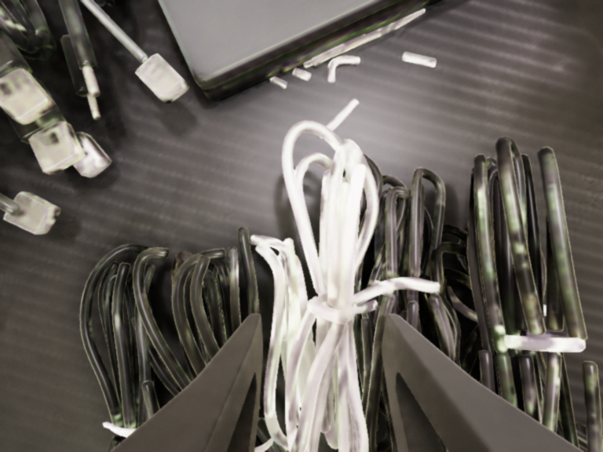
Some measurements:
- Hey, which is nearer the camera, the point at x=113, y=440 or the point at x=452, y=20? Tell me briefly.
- the point at x=113, y=440
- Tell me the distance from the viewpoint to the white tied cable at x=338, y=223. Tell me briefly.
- Estimated at 9.7 cm.
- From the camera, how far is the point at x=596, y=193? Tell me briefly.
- 13.8 cm or so.
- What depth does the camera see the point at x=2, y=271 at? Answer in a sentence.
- It's 13.7 cm away.
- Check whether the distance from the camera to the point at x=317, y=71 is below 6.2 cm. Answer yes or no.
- No
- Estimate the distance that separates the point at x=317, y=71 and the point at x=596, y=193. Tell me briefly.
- About 12.0 cm.
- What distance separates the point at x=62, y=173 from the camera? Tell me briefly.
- 13.8 cm from the camera.
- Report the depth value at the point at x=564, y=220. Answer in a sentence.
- It's about 8.9 cm away.
